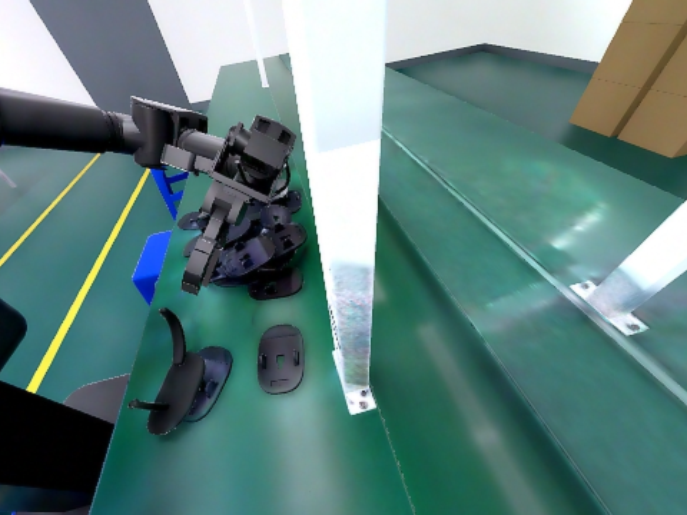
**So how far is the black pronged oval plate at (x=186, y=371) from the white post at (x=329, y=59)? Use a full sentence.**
The direct distance between the black pronged oval plate at (x=186, y=371) and the white post at (x=329, y=59) works out to 47.8 cm.

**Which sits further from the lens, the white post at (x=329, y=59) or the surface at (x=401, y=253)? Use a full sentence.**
From the camera's viewpoint, the farther of the surface at (x=401, y=253) and the white post at (x=329, y=59) is the surface at (x=401, y=253).

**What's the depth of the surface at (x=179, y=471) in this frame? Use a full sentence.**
The range from the camera to the surface at (x=179, y=471) is 35.6 cm.

